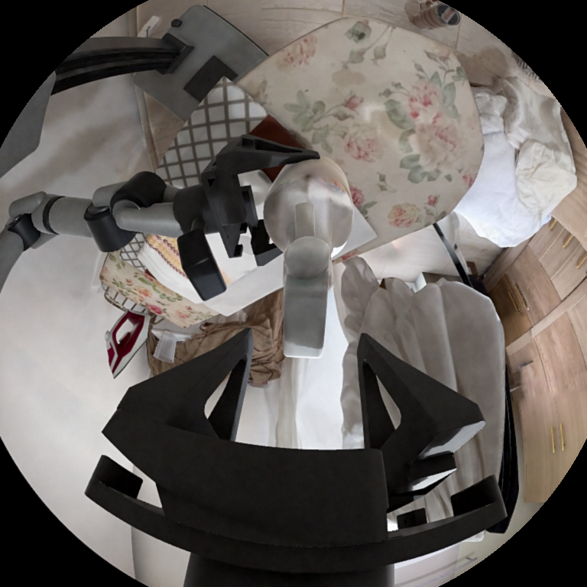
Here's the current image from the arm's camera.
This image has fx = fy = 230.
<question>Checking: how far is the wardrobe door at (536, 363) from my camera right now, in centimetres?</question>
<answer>89.2</answer>
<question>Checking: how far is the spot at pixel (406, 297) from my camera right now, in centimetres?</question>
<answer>38.2</answer>
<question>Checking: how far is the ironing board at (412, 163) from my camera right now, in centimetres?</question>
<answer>25.7</answer>
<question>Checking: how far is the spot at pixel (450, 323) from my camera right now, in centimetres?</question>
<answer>30.3</answer>
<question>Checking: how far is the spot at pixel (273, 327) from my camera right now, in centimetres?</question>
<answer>103.1</answer>
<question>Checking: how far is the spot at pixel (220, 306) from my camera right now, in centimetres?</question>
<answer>58.9</answer>
